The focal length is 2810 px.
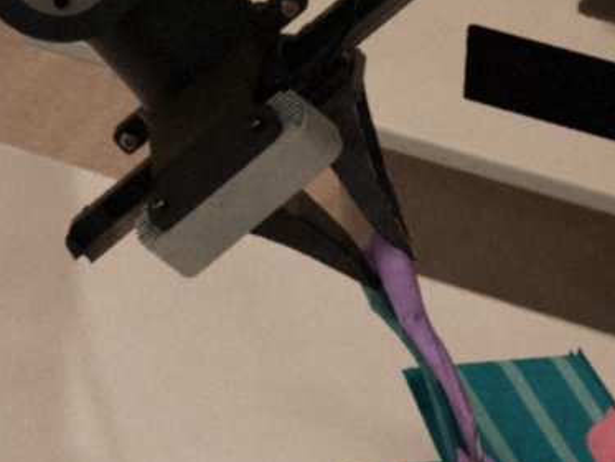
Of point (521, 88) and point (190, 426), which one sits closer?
point (190, 426)

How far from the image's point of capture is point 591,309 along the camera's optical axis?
1681 millimetres

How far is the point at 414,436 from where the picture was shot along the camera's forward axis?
1271 mm

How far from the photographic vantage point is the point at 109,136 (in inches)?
103.34

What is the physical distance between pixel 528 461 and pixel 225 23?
226mm

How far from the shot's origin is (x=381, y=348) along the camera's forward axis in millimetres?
1315

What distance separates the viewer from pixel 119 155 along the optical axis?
2603 millimetres

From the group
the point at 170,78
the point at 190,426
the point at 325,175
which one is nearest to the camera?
the point at 170,78

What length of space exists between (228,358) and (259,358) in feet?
0.048

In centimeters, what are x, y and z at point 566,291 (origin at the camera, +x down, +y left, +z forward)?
(3.6, -15.4, 168.0)

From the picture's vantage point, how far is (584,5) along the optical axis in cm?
152.1

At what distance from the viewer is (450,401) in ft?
3.529

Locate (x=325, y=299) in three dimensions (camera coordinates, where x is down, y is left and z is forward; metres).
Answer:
(0.033, -0.009, 1.340)

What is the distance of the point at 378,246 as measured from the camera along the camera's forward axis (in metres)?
1.076

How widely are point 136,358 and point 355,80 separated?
1.005 ft

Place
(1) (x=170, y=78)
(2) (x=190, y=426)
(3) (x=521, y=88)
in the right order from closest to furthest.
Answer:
(1) (x=170, y=78), (2) (x=190, y=426), (3) (x=521, y=88)

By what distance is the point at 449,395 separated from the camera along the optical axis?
3.519 feet

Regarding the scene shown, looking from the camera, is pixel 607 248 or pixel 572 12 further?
pixel 607 248

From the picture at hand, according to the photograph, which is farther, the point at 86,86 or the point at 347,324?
the point at 86,86

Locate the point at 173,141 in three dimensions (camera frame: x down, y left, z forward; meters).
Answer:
(-0.032, 0.047, 0.999)

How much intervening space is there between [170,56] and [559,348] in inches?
14.07

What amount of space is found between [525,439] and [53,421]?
0.246 meters

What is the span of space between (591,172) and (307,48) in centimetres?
39.6
